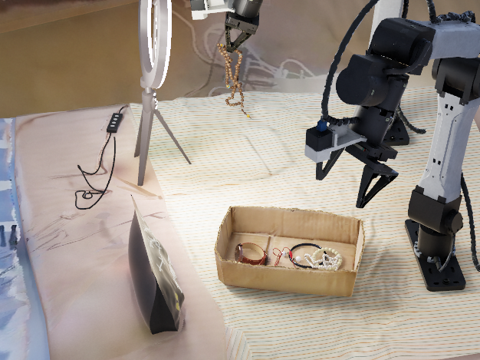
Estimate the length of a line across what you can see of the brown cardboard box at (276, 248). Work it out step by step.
Physical span ≈ 26.7 cm
Endpoints: (214, 244), (361, 255)
Span in pixels = sqrt((361 - 214)^2 + (255 - 244)^2) = 147 px
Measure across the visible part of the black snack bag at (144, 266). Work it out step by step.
Physical span ≈ 7.3 cm
Endpoints: (130, 272), (168, 257)
Span in pixels = sqrt((168 - 130)^2 + (272 - 257)^2) = 41 px
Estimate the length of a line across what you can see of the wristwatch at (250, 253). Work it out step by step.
Physical span ≈ 5.8 cm
Endpoints: (235, 250), (266, 257)
Span in pixels = sqrt((266 - 235)^2 + (257 - 250)^2) = 32 px
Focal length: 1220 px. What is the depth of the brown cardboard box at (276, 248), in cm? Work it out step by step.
Distance = focal length * physical span / span in pixels = 1220 * 26.7 / 147 = 221.6 cm
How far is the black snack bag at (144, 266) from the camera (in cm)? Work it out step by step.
Distance = focal length * physical span / span in pixels = 1220 * 7.3 / 41 = 217.2 cm
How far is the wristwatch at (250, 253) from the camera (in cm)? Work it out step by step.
Distance = focal length * physical span / span in pixels = 1220 * 5.8 / 32 = 221.1 cm
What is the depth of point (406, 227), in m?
2.287
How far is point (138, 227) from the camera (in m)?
2.161
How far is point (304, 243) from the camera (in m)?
2.254
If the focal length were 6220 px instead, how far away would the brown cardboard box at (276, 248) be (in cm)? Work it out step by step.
Distance = focal length * physical span / span in pixels = 6220 * 26.7 / 147 = 1129.8 cm
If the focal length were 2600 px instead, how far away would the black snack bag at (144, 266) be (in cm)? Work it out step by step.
Distance = focal length * physical span / span in pixels = 2600 * 7.3 / 41 = 462.9 cm
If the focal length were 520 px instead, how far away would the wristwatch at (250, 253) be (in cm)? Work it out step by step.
Distance = focal length * physical span / span in pixels = 520 * 5.8 / 32 = 94.2 cm
